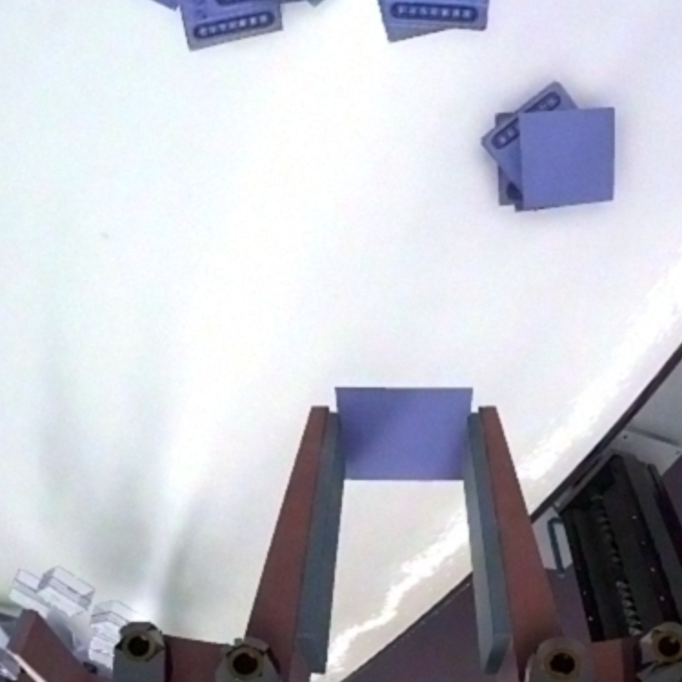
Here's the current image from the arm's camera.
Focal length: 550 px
Q: distance from the point at (528, 319) to the point at (391, 430), in centimetres?
A: 9.6
Q: Camera-wise, the point at (391, 430) or the point at (37, 439), which is closer?
A: point at (391, 430)
Q: The point at (528, 319) — depth, in centimetres?
A: 20.1
Q: What's the depth of the point at (70, 220) in this frame, in centimetres?
A: 19.6
